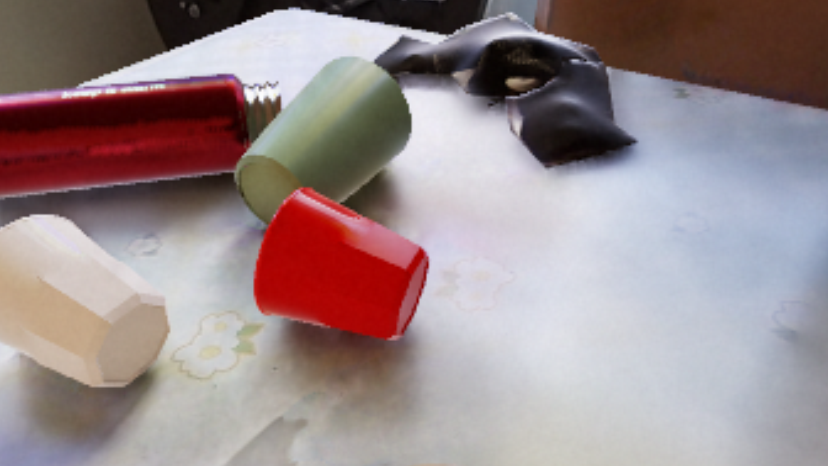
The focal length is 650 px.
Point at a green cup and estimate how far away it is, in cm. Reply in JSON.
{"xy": [346, 151], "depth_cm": 37.2}
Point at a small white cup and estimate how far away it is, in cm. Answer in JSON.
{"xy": [25, 262], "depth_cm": 27.6}
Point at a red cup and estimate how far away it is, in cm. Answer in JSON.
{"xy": [336, 242], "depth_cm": 28.7}
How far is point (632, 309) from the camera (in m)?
0.331
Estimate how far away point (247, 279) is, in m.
0.356
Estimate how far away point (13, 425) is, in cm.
28.3
